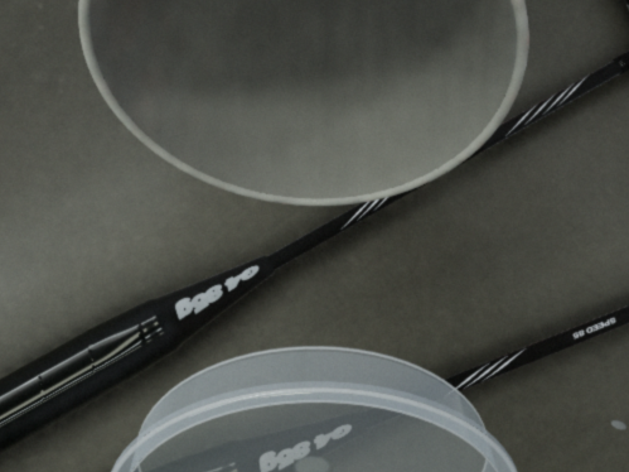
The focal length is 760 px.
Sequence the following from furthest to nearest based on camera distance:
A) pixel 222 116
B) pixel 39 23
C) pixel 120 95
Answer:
pixel 39 23, pixel 222 116, pixel 120 95

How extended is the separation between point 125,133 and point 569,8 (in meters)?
0.226

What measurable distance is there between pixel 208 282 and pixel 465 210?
0.121m

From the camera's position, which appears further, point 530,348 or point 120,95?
point 530,348

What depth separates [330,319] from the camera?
0.331m

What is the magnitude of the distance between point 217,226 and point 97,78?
230 mm

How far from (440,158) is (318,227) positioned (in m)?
0.203

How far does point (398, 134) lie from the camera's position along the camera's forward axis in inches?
5.44

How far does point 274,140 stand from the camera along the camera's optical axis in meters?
0.143

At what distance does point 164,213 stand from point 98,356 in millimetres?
76

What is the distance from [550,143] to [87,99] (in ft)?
0.722

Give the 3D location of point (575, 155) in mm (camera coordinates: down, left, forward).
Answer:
(-37, -121, 357)

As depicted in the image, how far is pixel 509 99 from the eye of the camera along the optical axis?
0.112 meters

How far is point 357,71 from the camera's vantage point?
154 mm

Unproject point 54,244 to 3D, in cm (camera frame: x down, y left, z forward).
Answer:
(0.4, 11.7, 34.0)

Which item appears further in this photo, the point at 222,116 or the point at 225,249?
the point at 225,249

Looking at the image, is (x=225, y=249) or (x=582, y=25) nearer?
(x=225, y=249)

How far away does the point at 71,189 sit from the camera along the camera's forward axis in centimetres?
34.8

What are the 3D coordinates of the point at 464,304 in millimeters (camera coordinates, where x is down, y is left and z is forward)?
(30, -65, 334)

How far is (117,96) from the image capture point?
12.0 cm

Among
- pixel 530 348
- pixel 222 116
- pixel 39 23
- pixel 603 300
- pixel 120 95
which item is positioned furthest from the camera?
pixel 39 23

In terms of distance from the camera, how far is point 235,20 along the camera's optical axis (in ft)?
0.513

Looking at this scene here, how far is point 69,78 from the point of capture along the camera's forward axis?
0.366m
